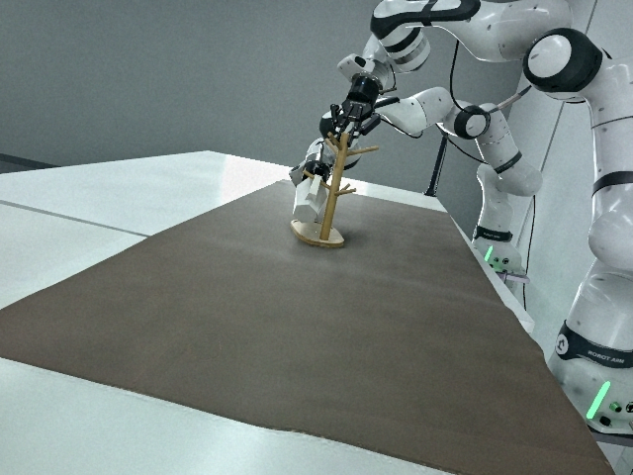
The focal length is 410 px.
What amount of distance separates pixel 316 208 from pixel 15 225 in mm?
656

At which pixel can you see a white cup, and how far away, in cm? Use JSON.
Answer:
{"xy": [310, 195], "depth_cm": 102.1}

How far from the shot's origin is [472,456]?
1.485ft

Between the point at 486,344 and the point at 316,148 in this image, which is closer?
the point at 486,344

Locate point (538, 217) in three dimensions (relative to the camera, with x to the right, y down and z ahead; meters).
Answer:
(1.281, -0.117, 2.391)

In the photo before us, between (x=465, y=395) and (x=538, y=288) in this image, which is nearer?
(x=465, y=395)

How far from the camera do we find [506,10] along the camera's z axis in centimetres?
80.8

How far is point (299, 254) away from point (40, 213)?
0.614 m

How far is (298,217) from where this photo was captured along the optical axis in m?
1.047

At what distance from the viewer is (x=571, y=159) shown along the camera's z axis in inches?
84.04

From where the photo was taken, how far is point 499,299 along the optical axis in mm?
947

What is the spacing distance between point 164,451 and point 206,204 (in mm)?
964

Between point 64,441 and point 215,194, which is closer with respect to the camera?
point 64,441

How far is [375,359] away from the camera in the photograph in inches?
23.78

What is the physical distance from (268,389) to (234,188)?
118.3 centimetres

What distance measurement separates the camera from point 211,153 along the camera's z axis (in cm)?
242.6

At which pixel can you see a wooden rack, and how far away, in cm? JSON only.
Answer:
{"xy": [321, 238], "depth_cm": 109.3}

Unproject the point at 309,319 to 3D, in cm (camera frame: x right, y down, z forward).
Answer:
(-1.2, 13.5, 68.8)

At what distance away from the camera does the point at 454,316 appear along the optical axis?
2.595 ft
